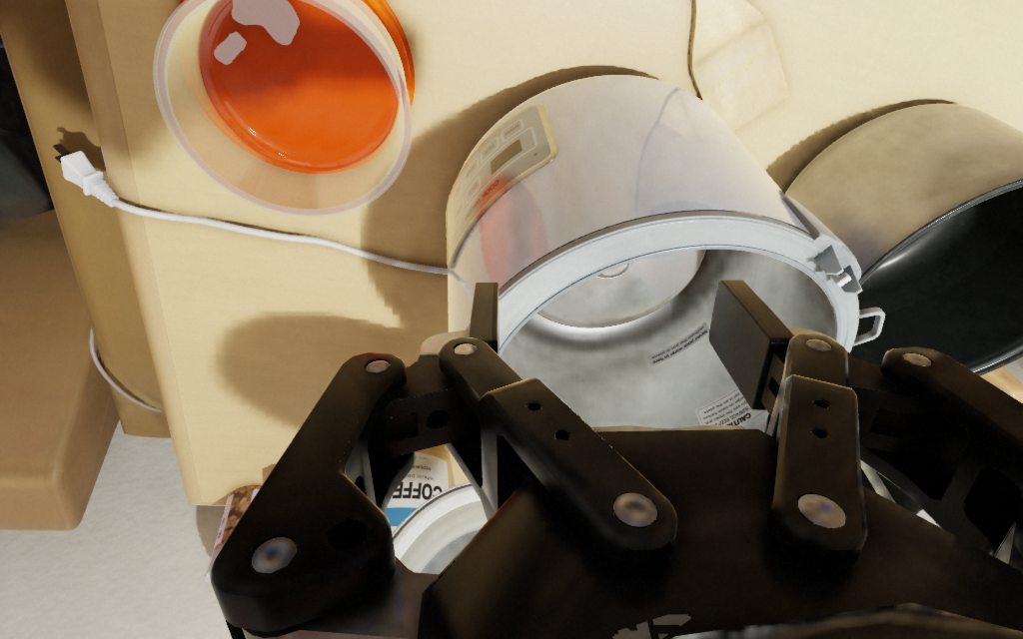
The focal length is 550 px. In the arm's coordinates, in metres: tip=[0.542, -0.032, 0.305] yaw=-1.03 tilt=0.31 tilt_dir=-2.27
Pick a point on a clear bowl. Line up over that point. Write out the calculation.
Clear bowl: at (303, 93)
Spot straight below the gripper: (506, 14)
Offset right in the picture ≈ -0.148 m
Offset up in the picture ≈ -0.043 m
Picture right, in the arm's axes = (cos(yaw), sin(yaw)) = (cos(-1.03), sin(-1.03)) = (0.515, -0.857)
Picture up, in the arm's axes = (-sin(yaw), cos(yaw)) = (0.857, 0.515)
Move = offset right * picture right + offset up * picture up = -0.148 * (0.515, -0.857) + (-0.043) * (0.857, 0.515) = (-0.113, 0.105) m
Goal = tip + move = (0.542, -0.032) + (-0.113, 0.105) = (0.429, 0.073) m
Length of the move = sqrt((-0.113)^2 + 0.105^2) = 0.154 m
Lined up to begin with (within 0.02 m)? 0.154 >= 0.02, so no
